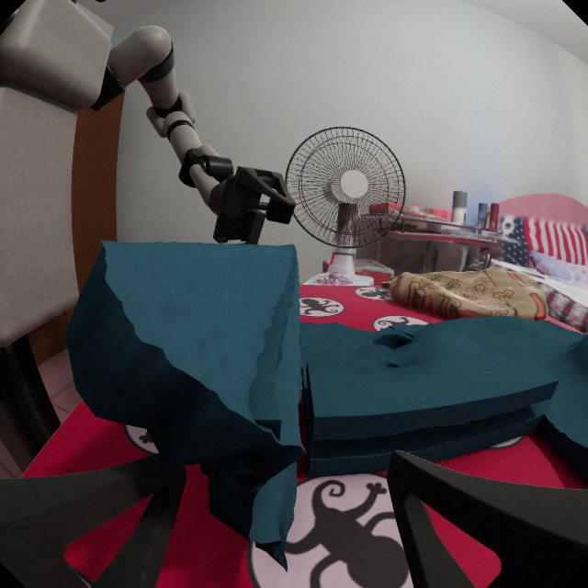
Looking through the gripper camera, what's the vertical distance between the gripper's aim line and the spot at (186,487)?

83 mm down

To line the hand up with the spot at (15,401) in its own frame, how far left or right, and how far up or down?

407 mm to the left, 108 mm down

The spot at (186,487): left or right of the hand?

left

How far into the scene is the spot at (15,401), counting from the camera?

229 mm

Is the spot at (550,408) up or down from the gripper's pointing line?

down

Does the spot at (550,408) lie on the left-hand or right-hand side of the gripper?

right

